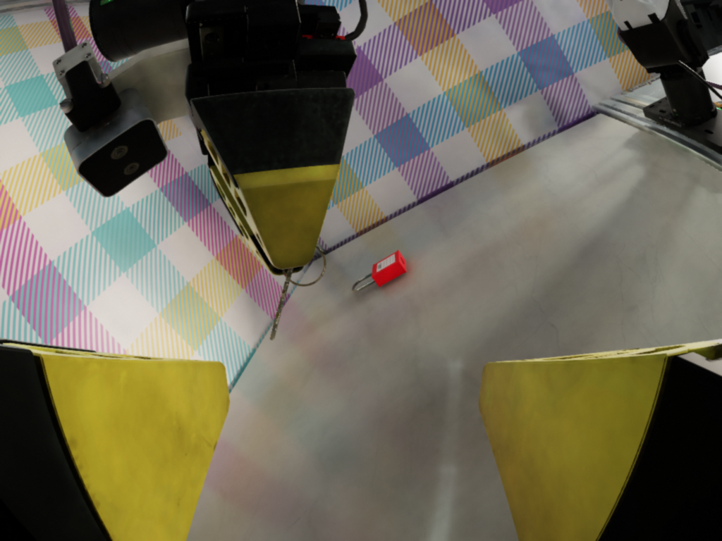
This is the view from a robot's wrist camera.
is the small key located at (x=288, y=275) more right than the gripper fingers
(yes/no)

no

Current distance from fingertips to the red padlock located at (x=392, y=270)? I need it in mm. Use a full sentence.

The gap from the gripper tips to the red padlock located at (x=392, y=270) is around 389 mm.

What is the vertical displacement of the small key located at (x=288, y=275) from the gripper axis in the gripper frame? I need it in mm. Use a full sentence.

On the wrist cam picture, the small key located at (x=288, y=275) is away from where the fingers aim, vertically, by 22 mm up.

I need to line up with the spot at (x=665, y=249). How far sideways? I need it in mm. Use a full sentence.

The left/right displacement of the spot at (x=665, y=249) relative to the tool tip is 249 mm right.

